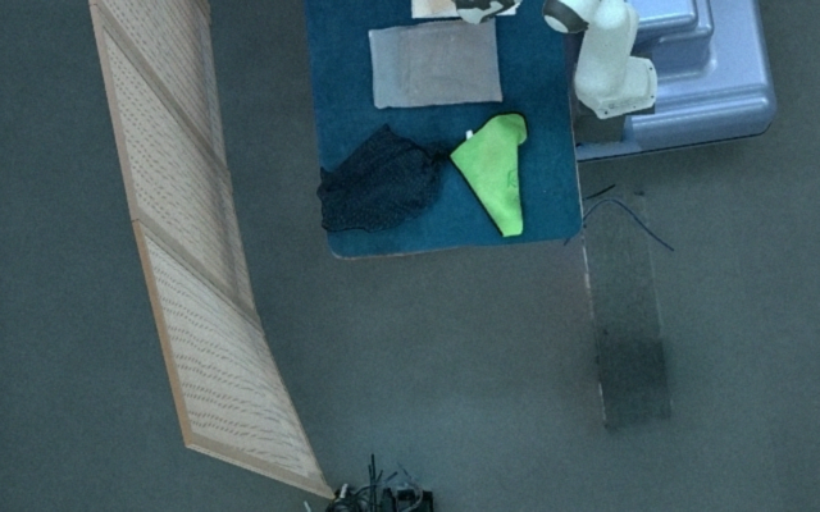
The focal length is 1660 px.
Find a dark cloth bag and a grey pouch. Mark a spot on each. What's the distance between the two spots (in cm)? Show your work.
Dark cloth bag: pixel (395, 170), depth: about 452.1 cm
Grey pouch: pixel (472, 65), depth: about 456.4 cm
Offset across the image: about 36.0 cm
Depth offset = 456.4 - 452.1 = 4.3 cm
Straight-line distance = sqrt(offset across the image^2 + depth offset^2) = sqrt(36.0^2 + 4.3^2) = 36.3 cm
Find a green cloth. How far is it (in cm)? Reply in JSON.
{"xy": [492, 167], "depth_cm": 451.8}
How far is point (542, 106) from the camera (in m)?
4.551
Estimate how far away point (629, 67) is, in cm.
444.1
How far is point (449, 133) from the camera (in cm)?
455.5
